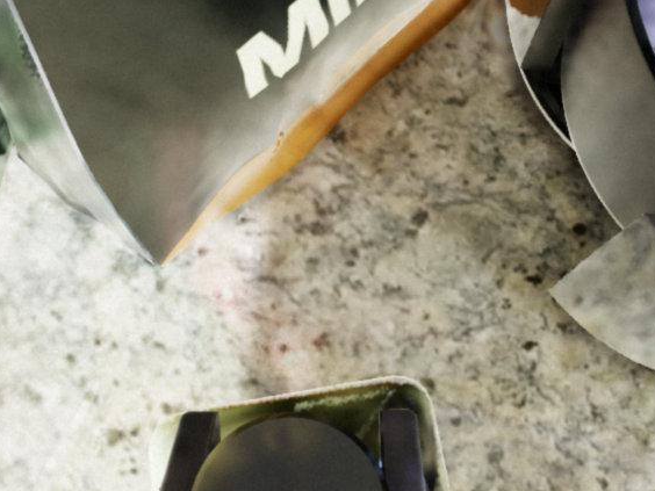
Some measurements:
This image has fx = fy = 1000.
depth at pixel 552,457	45.4 cm.
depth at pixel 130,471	45.5 cm.
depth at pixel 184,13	32.7 cm.
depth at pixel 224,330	47.3 cm.
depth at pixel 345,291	47.8 cm.
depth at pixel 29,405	46.4 cm.
